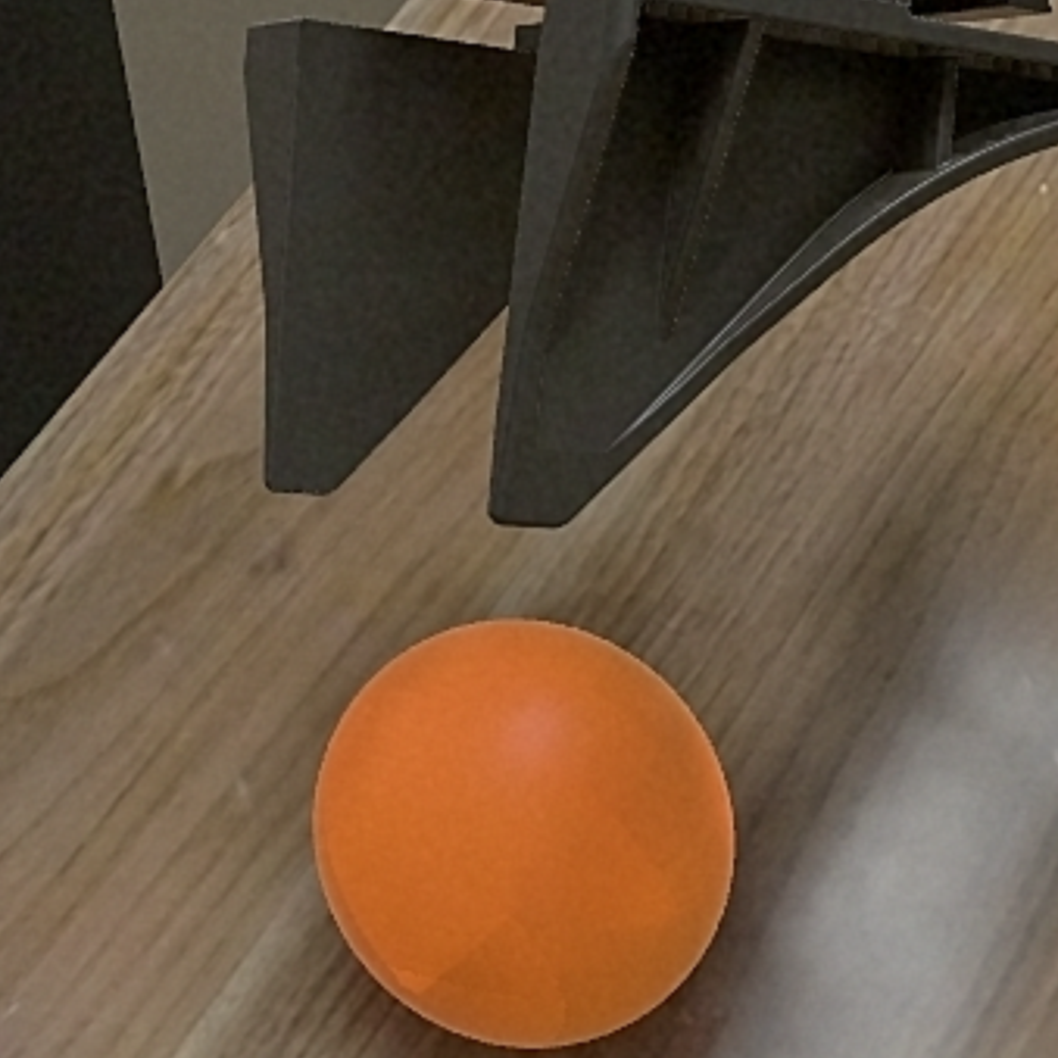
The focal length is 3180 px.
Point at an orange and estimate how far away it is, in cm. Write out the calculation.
Pixel: (553, 800)
Endpoints: (522, 621), (522, 1048)
Span in pixels = 1048 - 621 = 427 px
Real span: about 7.6 cm
Depth = focal length * real span / span in pixels = 3180 * 7.6 / 427 = 56.6 cm
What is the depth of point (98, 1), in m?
1.112
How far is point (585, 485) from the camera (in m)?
0.458
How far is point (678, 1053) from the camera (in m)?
0.599
